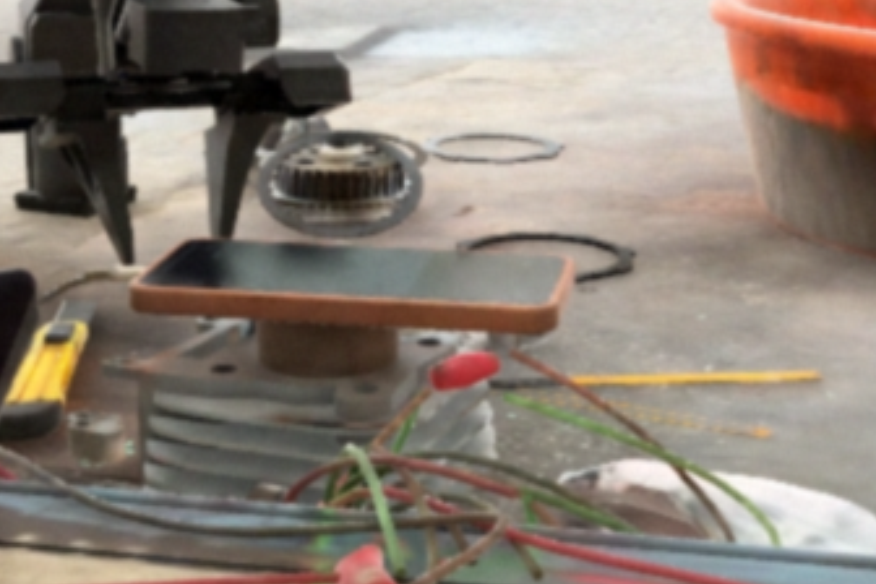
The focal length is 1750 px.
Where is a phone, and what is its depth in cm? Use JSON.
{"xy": [486, 293], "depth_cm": 67.3}
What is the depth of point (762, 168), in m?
1.22
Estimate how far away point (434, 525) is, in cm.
48.0
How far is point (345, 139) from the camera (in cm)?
126.0
